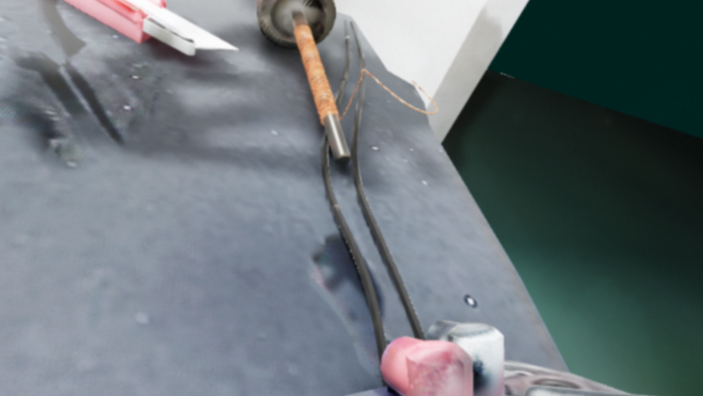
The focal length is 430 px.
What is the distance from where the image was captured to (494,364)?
0.276 feet

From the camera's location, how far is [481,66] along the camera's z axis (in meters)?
1.00

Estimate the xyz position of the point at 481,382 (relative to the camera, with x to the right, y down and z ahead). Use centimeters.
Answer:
(2.6, 3.6, 8.3)

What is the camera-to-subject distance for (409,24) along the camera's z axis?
1177mm

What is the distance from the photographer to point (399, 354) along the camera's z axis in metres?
0.08

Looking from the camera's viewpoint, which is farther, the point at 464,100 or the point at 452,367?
the point at 464,100

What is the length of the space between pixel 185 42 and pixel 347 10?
1565mm

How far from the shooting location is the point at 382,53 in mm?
1305

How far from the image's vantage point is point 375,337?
0.421 feet

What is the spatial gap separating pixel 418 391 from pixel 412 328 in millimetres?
67

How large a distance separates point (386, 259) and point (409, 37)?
3.692 feet

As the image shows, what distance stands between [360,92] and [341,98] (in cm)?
1.8

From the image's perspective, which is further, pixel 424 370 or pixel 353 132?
pixel 353 132

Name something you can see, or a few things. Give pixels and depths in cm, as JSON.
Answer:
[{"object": "motor component", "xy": [296, 11], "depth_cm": 23.9}, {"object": "red utility knife", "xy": [132, 14], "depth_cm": 19.2}]

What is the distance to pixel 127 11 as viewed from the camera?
19.2cm

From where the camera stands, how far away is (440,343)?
76mm

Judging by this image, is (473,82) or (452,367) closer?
(452,367)

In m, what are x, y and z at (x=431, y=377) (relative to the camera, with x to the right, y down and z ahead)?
(0.013, 0.029, 0.069)
